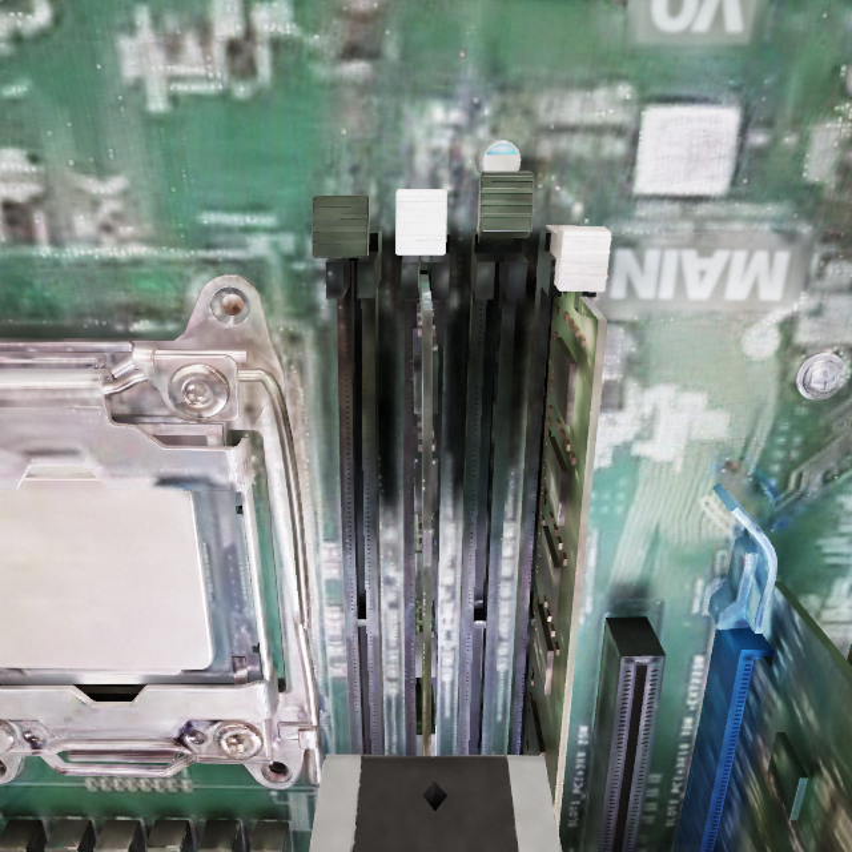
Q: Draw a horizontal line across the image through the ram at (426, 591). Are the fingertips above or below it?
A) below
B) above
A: A
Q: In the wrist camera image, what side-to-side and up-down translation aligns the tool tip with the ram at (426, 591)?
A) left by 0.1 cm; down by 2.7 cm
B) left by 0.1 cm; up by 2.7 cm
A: B
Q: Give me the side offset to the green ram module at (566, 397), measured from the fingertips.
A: Right by 1.7 cm.
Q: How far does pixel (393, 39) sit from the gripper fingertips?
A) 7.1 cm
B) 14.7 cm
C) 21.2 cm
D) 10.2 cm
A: D
